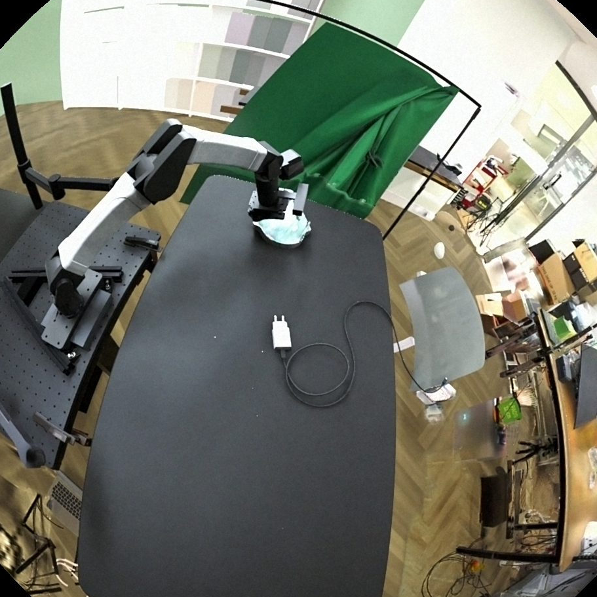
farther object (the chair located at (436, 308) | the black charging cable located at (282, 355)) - the chair
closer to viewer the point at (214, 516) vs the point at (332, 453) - the point at (214, 516)
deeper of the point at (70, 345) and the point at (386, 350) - the point at (386, 350)
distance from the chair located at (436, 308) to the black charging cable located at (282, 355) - 71.2 cm
